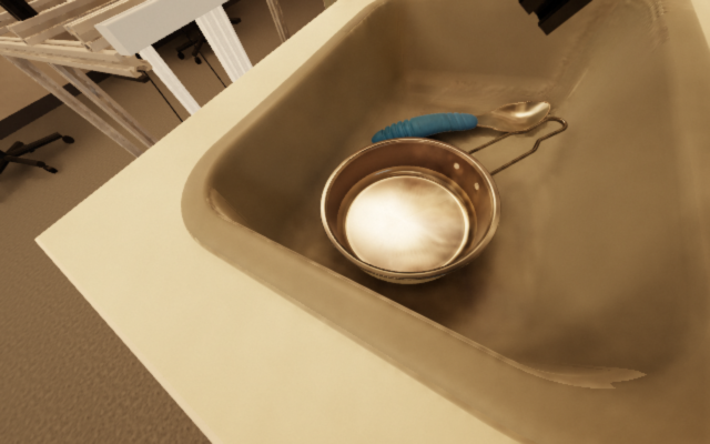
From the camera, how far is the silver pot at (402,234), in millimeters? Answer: It's 142 millimetres away.
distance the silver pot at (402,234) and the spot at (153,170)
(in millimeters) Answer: Around 142 millimetres, point to point.
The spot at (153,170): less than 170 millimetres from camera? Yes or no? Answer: Yes
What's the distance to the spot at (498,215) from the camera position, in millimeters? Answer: 108 millimetres.
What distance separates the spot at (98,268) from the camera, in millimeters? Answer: Roughly 85 millimetres.
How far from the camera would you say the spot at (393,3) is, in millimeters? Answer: It's about 176 millimetres away.
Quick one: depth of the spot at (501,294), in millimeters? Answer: Close to 113 millimetres.
